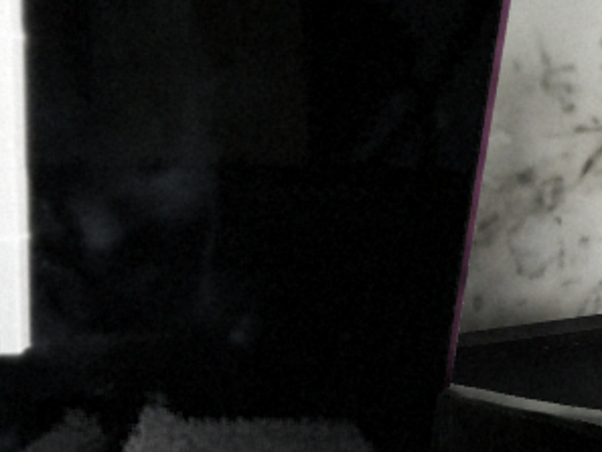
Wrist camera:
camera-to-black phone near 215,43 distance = 65 mm
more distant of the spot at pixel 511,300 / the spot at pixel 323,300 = the spot at pixel 511,300
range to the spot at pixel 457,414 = 70 mm
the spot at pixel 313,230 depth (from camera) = 70 mm
